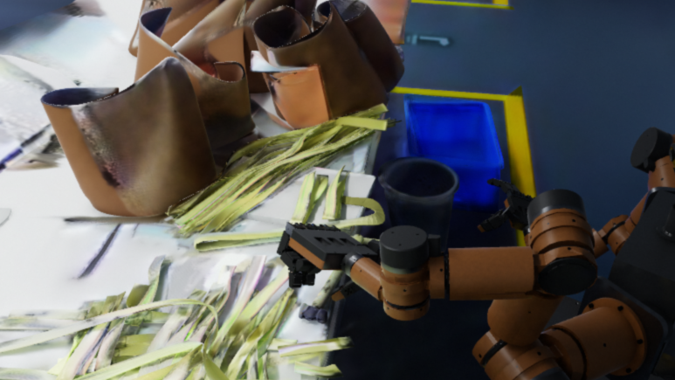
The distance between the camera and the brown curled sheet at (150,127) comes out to 162 centimetres.
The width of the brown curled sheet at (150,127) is 32 centimetres.
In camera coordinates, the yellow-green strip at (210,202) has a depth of 175 centimetres.
